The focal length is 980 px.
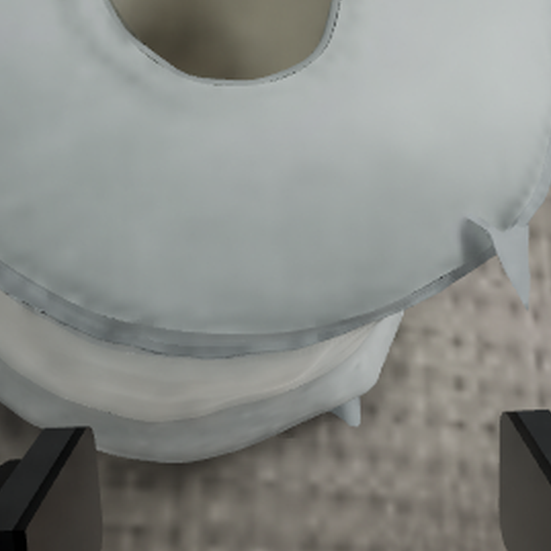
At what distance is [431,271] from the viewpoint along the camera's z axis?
15.6 cm

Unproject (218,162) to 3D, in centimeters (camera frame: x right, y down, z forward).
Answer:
(-0.9, -1.7, 15.0)

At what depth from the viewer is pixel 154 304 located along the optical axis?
0.471 feet

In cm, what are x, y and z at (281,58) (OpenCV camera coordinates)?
(0.1, -4.5, 20.0)

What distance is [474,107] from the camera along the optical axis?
164mm

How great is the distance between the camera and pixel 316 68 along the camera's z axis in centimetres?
15.9

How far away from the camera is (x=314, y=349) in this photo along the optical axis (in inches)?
6.81

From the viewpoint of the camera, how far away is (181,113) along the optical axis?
15.2 cm

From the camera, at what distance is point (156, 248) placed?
0.476 feet

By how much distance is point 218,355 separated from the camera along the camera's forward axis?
14.9 cm

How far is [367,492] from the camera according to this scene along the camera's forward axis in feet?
0.783
